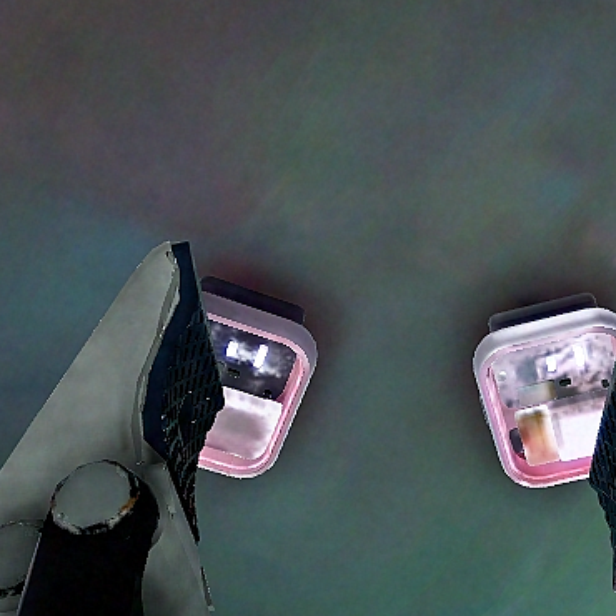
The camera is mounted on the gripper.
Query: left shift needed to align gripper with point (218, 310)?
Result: yes
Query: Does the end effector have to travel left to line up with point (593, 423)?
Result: no
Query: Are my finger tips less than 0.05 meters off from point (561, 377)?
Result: no
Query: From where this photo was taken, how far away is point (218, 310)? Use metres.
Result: 0.197
